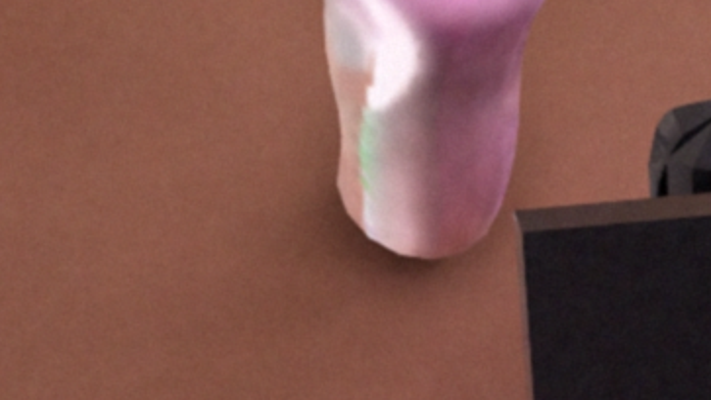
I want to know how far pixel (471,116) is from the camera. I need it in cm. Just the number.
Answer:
40.2
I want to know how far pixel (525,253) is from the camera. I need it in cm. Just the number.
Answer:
27.1
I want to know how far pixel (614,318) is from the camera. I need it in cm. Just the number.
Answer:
27.3
